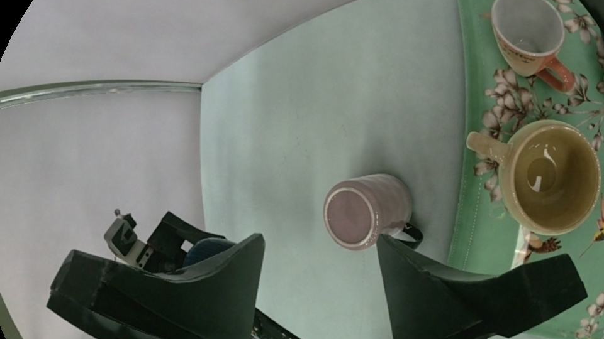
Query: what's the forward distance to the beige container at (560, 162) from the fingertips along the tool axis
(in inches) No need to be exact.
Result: Roughly 2 inches.
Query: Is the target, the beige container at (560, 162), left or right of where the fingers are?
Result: I'm going with right.
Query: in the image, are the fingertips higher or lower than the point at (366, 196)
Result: The fingertips are lower in the image.
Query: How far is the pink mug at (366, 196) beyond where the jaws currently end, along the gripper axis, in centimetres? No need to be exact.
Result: Roughly 9 centimetres ahead of the tips.
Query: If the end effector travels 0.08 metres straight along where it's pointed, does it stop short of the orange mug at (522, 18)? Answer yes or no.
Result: yes
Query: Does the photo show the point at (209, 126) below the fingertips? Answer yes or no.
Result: No.
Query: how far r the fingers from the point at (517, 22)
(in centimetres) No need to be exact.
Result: It measures 29 centimetres.
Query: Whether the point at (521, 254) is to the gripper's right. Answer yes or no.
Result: yes
